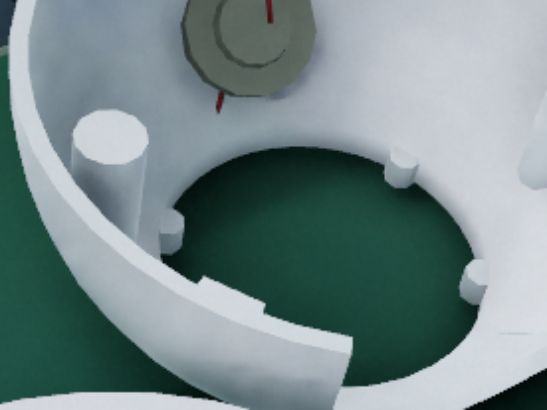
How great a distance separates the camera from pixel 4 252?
0.191 m

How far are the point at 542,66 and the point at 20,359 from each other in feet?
0.239

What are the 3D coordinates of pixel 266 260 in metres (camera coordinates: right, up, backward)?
(-0.001, -0.007, -0.195)

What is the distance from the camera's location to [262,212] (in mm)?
200

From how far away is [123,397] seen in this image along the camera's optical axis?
0.137 m

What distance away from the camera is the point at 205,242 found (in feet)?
0.643

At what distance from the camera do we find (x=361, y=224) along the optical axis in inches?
7.93

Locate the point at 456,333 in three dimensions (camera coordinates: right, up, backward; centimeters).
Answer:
(2.2, -1.6, -19.2)

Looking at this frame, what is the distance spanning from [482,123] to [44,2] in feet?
0.199

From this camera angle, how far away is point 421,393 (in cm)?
17.6

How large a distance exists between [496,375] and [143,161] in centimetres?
4.7

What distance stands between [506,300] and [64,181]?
2.40 inches

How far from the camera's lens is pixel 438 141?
0.667 feet

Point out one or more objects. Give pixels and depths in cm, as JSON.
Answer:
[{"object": "housing", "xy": [490, 86], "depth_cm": 20.1}]

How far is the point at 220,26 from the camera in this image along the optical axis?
0.196 meters
